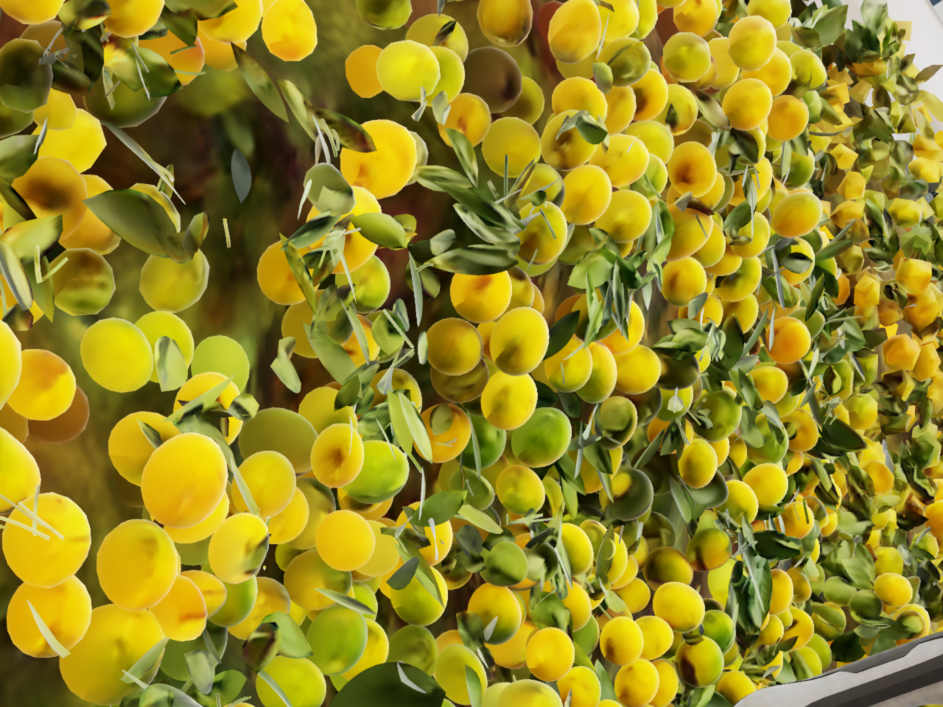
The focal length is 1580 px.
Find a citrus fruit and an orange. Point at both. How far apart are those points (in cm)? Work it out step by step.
Citrus fruit: pixel (689, 612), depth ≈ 179.9 cm
Orange: pixel (543, 647), depth ≈ 155.7 cm
Difference in the image plane ≈ 17.8 cm
Depth difference = 179.9 - 155.7 = 24.2 cm
Total distance = sqrt(difference in the image plane^2 + depth difference^2) = sqrt(17.8^2 + 24.2^2) = 30.0 cm
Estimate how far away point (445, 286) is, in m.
1.57
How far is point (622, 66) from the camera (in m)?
1.55
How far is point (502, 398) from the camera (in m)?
1.46
